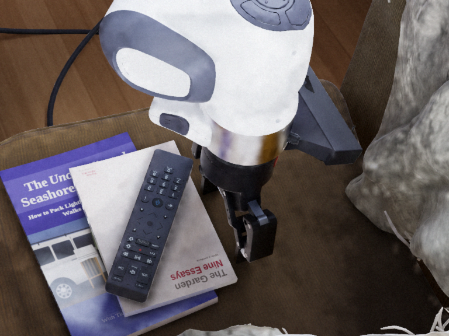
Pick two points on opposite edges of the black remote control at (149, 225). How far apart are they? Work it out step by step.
Actual size ≈ 4.5 cm
Edges: (129, 218), (170, 232)
Apparent size = sqrt((170 - 129)^2 + (232 - 218)^2) = 43 px
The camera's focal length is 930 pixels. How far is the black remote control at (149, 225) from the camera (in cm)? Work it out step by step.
Depth = focal length * actual size / apparent size = 930 * 4.5 / 43 = 97.3 cm
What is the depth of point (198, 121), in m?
0.831
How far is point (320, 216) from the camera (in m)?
1.035
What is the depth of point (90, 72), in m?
1.786
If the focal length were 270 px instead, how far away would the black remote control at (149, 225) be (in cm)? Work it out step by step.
Depth = focal length * actual size / apparent size = 270 * 4.5 / 43 = 28.3 cm
